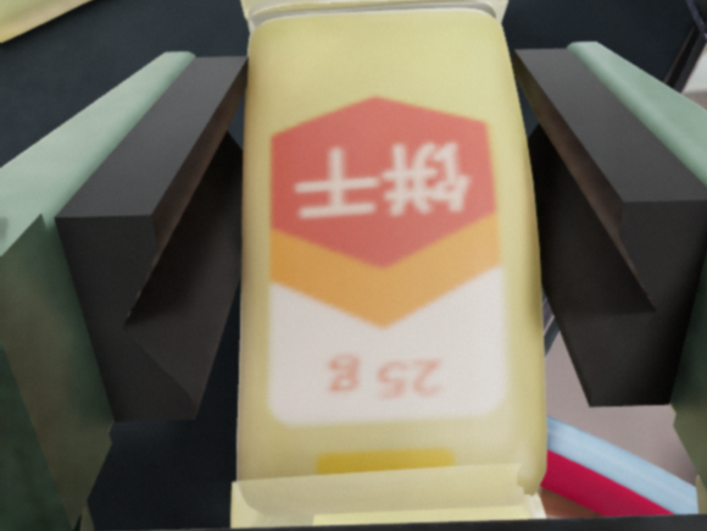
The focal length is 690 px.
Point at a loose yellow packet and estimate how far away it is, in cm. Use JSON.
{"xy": [411, 214], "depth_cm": 8.4}
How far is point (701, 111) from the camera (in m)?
0.070
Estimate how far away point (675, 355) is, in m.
0.062
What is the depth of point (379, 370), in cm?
7.8
